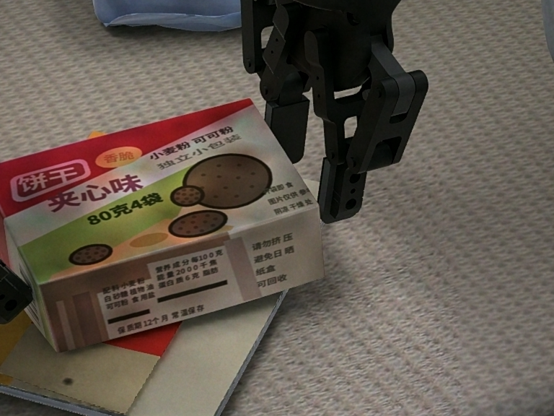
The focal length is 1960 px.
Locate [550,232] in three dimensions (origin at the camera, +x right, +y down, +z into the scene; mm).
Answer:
(147, 13, 1053)

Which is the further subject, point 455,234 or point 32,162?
point 455,234

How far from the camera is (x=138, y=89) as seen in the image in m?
1.149

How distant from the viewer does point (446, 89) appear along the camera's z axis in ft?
3.817

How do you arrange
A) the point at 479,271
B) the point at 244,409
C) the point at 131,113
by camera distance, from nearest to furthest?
the point at 244,409 < the point at 479,271 < the point at 131,113

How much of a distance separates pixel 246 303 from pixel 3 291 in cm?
13.1

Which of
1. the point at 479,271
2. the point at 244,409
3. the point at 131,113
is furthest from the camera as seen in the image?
the point at 131,113

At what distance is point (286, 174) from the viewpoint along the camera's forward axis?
0.972 meters

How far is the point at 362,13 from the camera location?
910mm

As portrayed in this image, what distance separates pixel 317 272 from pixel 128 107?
0.692ft

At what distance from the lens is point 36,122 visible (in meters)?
1.117

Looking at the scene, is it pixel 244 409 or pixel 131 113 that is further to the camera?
pixel 131 113

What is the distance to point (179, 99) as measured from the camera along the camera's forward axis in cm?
114.3

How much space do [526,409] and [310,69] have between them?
19.6cm

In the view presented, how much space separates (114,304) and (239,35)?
0.315 metres

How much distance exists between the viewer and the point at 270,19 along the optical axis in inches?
39.38

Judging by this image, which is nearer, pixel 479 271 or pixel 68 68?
pixel 479 271

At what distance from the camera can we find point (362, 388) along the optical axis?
945mm

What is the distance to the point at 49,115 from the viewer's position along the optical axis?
112.3 centimetres

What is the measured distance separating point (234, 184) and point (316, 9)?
96 millimetres

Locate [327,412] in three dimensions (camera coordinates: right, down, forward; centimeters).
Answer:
(2.4, 9.7, 93.0)

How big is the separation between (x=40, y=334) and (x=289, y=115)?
0.173 metres

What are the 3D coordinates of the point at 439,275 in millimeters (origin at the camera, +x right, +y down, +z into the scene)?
(85, 35, 1019)
